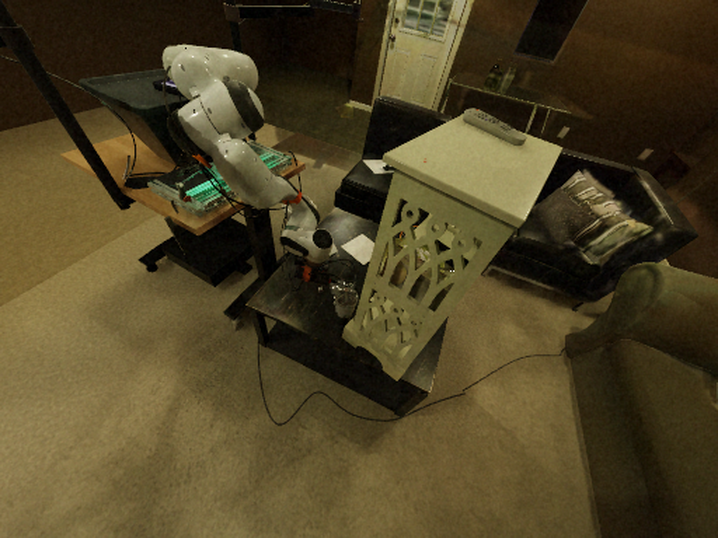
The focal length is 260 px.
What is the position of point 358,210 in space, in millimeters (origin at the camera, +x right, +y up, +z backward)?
(-5, 438, -1933)

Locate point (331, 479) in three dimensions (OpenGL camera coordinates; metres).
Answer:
(-0.109, -0.840, -1.023)

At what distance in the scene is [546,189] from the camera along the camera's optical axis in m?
1.849

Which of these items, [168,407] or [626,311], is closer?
[168,407]

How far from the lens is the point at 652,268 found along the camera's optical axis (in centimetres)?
120.7

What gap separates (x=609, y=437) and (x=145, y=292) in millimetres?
2388

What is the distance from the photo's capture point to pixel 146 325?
1.320 m

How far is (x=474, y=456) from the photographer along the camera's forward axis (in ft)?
3.771

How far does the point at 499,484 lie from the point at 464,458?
0.519 ft

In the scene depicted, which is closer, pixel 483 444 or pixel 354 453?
pixel 354 453

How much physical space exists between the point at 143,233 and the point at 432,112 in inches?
86.42

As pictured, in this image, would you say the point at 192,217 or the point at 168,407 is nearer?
the point at 192,217

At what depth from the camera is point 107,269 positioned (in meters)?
1.507

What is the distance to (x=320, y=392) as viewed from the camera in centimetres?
121.9

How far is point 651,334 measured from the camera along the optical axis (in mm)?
1193

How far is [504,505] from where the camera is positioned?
1051mm

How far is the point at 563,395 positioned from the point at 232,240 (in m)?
2.086
